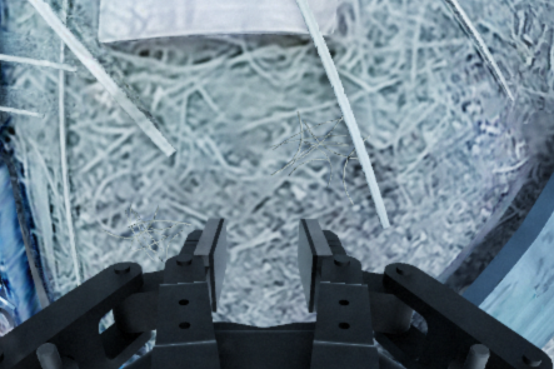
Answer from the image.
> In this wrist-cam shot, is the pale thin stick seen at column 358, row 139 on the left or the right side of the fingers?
It's right for the pale thin stick seen at column 358, row 139.
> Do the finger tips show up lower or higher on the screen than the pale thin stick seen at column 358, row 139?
In the photo, the finger tips appear lower than the pale thin stick seen at column 358, row 139.
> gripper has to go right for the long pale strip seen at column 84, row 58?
no
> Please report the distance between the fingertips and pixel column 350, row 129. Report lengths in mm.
Pixel column 350, row 129 is 177 millimetres away.
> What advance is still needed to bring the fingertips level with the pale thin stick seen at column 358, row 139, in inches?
Approx. 6.3 inches.
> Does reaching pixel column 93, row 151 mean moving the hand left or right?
Should be left.
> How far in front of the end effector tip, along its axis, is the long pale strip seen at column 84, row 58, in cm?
Roughly 14.7 centimetres.
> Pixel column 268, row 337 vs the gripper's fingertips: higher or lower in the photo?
Pixel column 268, row 337 is lower in the photo.
